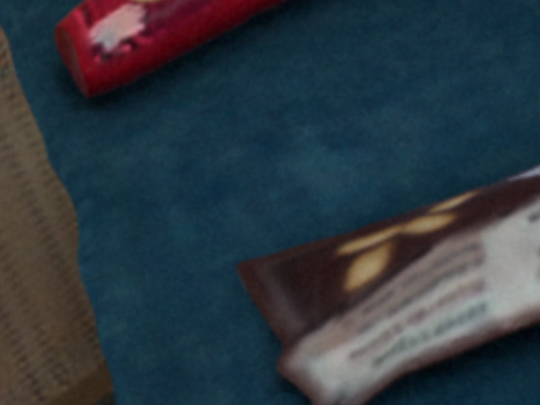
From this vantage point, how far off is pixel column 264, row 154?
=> 68.5cm
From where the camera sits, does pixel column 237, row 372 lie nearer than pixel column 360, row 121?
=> yes
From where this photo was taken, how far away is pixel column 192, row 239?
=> 65.3cm
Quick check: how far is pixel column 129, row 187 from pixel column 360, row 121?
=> 9.9cm
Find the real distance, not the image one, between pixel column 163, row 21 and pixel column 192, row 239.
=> 12.7cm
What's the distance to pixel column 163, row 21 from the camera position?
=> 73.6cm
